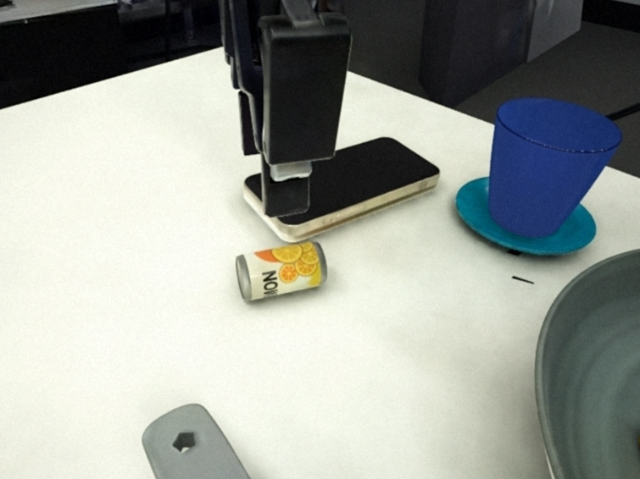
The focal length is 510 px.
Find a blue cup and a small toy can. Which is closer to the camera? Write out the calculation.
Blue cup: pixel (523, 201), depth ≈ 34.1 cm
Small toy can: pixel (278, 267), depth ≈ 29.7 cm
Depths: 29.7 < 34.1
Closer to the camera: small toy can
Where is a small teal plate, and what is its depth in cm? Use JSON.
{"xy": [582, 227], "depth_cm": 36.6}
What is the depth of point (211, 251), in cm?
34.3
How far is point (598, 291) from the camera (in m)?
0.248
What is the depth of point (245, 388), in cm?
26.0
